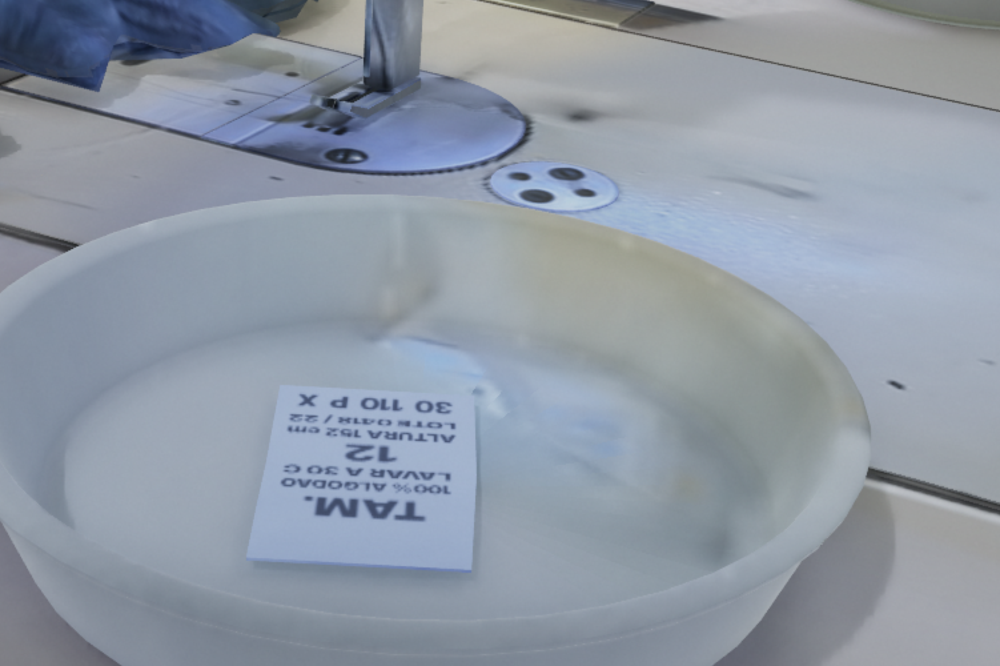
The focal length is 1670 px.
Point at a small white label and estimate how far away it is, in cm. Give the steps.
Location: (366, 450)
Opposite edges: (263, 472), (476, 484)
Size in the image = sqrt((476 - 263)^2 + (484 - 472)^2) = 213 px
Actual size: about 2.6 cm
Distance = focal length * actual size / size in the image = 1670 * 2.6 / 213 = 20.4 cm
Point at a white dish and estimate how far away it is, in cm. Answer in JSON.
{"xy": [689, 405], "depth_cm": 23.7}
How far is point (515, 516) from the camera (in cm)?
20.8
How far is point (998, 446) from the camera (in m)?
0.242
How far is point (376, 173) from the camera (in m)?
0.313
